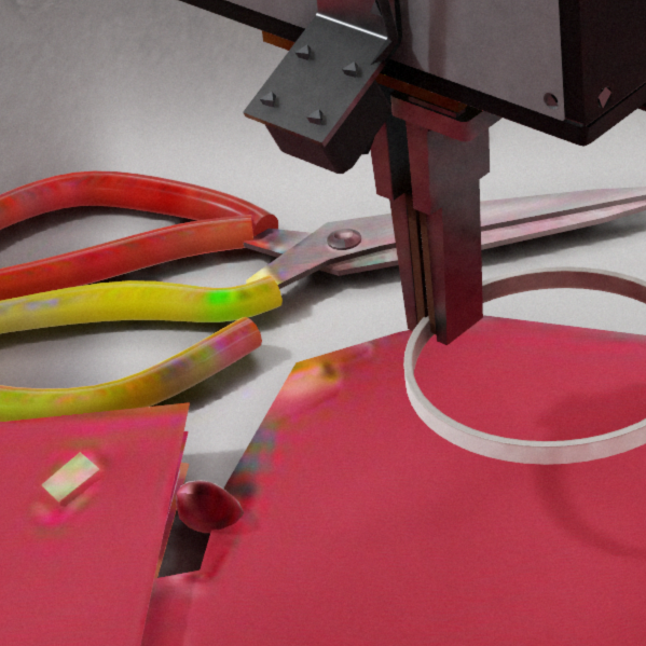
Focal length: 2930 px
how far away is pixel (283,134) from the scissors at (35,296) 181 mm.
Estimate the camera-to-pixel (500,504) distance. 814 mm.
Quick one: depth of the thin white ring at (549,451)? 770 mm.
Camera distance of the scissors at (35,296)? 909 mm.
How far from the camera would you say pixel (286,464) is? 836 mm.
